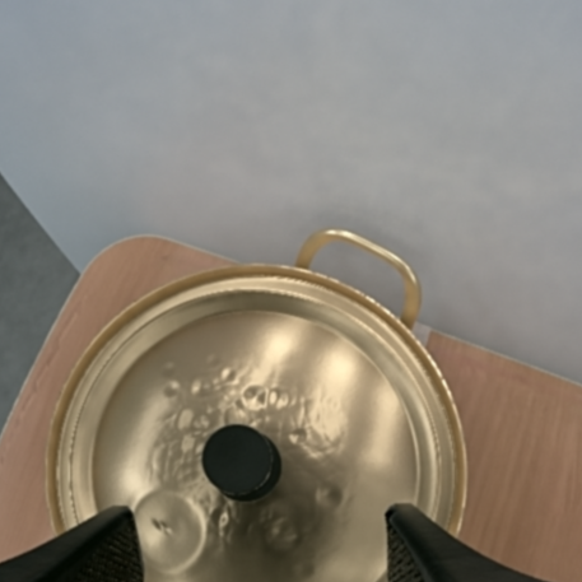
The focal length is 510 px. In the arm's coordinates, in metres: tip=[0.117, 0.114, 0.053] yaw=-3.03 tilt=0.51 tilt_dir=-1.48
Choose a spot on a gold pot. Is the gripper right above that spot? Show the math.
Gold pot: pixel (413, 312)
Where the gripper would land: (277, 531)
Error right in the image ≈ 0.057 m
Error up in the image ≈ 0.083 m
Image right, in the arm's axes = (cos(yaw), sin(yaw)) = (cos(-3.03), sin(-3.03)) = (-0.994, -0.111)
Image up, in the arm's axes = (-sin(yaw), cos(yaw)) = (0.111, -0.994)
Move = error right × image right + error up × image up = 0.057 × (-0.994, -0.111) + 0.083 × (0.111, -0.994) = (-0.047, -0.089) m
Goal = tip + move = (0.117, 0.114) + (-0.047, -0.089) = (0.070, 0.025) m
Distance to move = √((-0.047)² + (-0.089)²) = 0.101 m
Lined up (within 0.02 m)? 0.101 ≥ 0.02, so no
